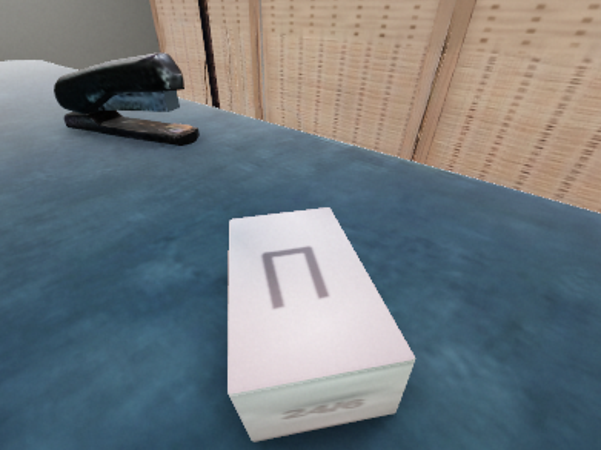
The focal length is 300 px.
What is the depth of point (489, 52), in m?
0.51
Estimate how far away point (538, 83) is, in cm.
48.1
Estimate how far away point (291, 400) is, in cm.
5.8
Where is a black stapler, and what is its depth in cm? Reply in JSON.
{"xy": [94, 105], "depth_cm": 23.5}
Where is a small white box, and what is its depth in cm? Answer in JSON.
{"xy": [308, 341], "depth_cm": 6.0}
